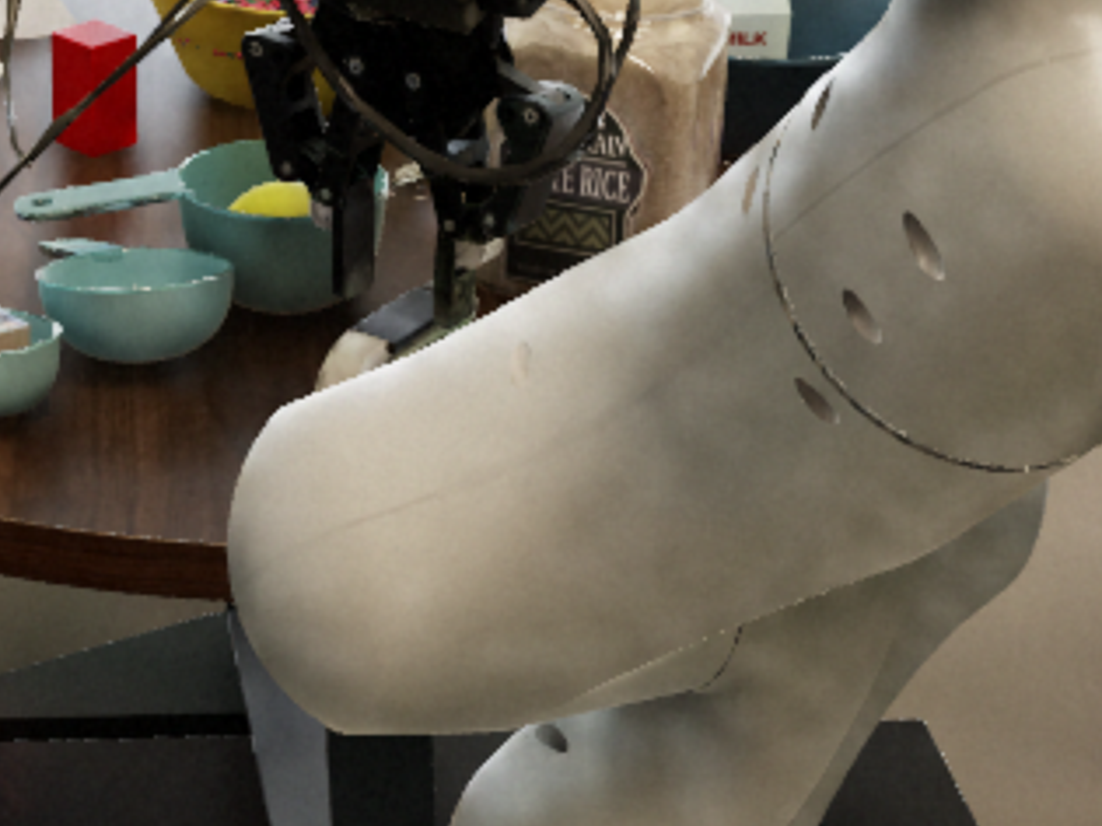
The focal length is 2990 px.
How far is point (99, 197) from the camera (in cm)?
128.0
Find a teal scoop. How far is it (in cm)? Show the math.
Position in the image: (89, 306)
Edges: (42, 294), (227, 313)
Apparent size = √((227 − 42)² + (313 − 294)²) = 186 px
Physical size ≈ 7.5 cm
Depth = focal length × physical size ÷ apparent size = 2990 × 7.5 ÷ 186 = 120.6 cm
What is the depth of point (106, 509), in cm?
114.7
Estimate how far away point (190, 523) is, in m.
1.142
